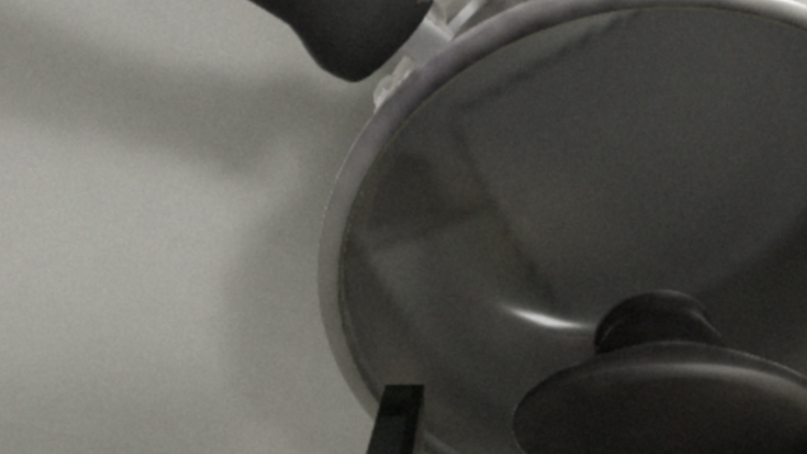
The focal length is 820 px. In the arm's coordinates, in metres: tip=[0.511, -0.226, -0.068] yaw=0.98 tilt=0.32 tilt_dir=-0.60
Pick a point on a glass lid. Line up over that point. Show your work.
Glass lid: at (598, 217)
Going straight down, the gripper lands at: (626, 342)
Offset right in the image ≈ -0.008 m
Offset up in the image ≈ 0.030 m
Image right, in the arm's axes = (cos(yaw), sin(yaw)) = (cos(0.98), sin(0.98)) = (0.557, 0.830)
Image up, in the arm's axes = (-sin(yaw), cos(yaw)) = (-0.830, 0.557)
Move = offset right × image right + offset up × image up = -0.008 × (0.557, 0.830) + 0.030 × (-0.830, 0.557) = (-0.029, 0.010) m
Goal = tip + move = (0.511, -0.226) + (-0.029, 0.010) = (0.482, -0.216) m
Distance to move = √((-0.029)² + 0.010²) = 0.031 m
Lined up already (within 0.02 m)? 0.031 ≥ 0.02, so no
